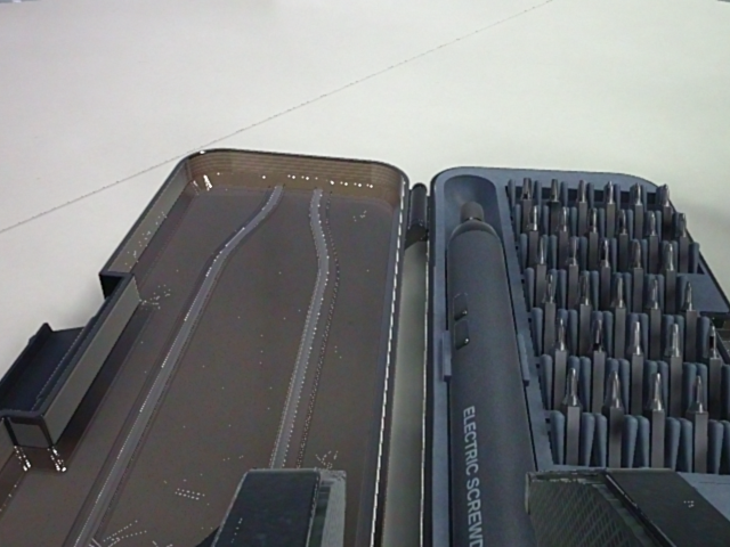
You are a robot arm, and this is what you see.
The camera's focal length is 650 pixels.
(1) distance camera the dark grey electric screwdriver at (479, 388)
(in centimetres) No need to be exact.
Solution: 13 centimetres
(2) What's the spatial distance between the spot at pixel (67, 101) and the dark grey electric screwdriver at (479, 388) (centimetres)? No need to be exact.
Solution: 28 centimetres
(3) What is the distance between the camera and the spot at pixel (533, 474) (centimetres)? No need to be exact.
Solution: 9 centimetres
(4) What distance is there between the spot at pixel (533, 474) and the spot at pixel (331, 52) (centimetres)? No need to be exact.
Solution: 34 centimetres
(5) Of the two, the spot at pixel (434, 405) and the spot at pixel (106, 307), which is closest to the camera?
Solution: the spot at pixel (434, 405)
